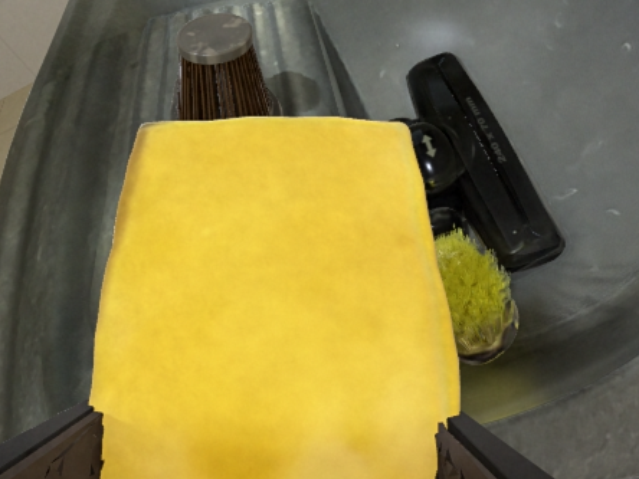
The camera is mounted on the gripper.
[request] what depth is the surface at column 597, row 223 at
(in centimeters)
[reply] 33.4 cm
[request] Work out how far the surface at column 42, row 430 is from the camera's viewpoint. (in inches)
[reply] 2.4 in
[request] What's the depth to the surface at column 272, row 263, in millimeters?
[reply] 91 mm
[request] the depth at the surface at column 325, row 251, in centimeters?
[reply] 9.2 cm
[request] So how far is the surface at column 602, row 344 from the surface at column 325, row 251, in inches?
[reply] 8.8 in
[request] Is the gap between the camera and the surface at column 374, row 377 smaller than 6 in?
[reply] yep
